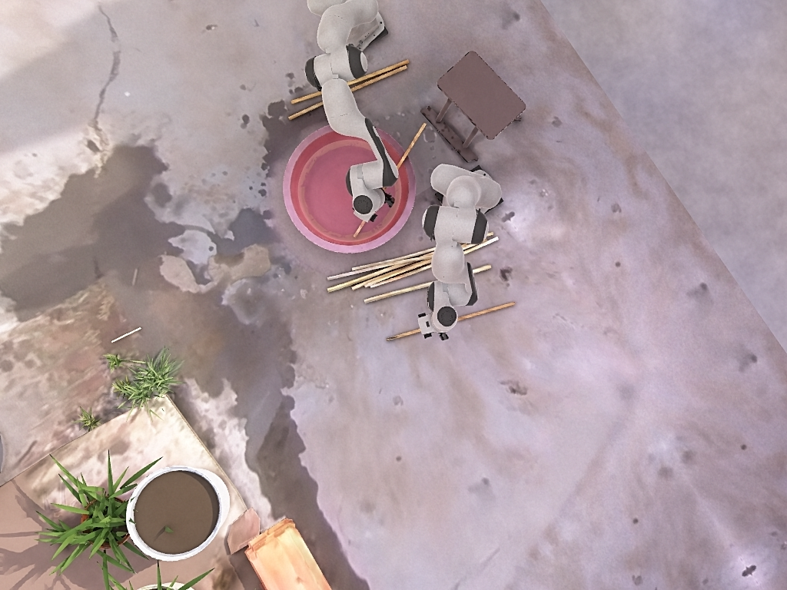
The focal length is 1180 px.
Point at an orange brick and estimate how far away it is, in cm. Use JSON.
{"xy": [268, 552], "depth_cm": 431.5}
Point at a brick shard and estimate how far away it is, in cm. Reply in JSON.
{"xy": [242, 529], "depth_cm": 435.3}
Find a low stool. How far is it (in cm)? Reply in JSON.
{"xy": [492, 109], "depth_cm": 434.8}
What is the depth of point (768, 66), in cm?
460.6
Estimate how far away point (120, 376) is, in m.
4.470
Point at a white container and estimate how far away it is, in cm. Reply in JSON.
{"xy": [166, 491], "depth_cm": 405.0}
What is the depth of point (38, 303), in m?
4.497
